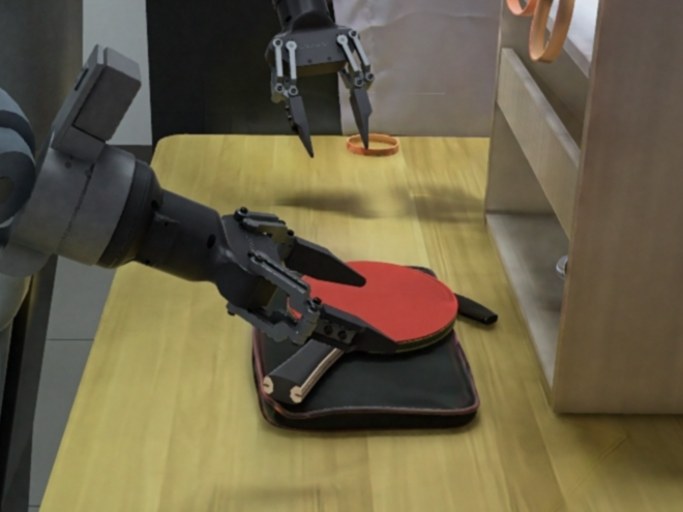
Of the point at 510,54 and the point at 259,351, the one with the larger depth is the point at 510,54.
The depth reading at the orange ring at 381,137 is 60.0 in.
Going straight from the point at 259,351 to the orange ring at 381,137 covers 25.0 in.
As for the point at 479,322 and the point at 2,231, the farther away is the point at 479,322.
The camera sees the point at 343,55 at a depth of 42.7 in.
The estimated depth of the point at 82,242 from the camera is 25.7 in.
